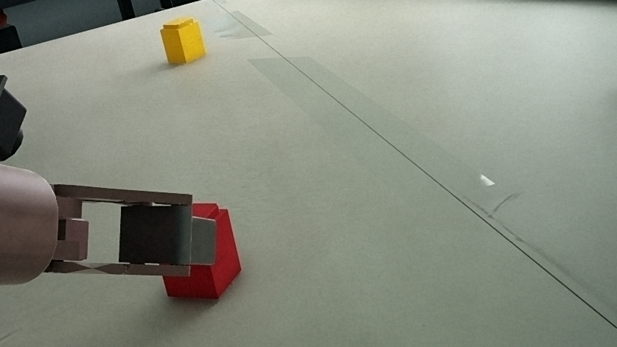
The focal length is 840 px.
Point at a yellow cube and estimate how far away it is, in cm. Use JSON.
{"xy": [188, 36], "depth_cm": 93.1}
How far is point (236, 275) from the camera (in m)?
0.47
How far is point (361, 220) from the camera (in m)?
0.50
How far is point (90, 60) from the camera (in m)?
1.06
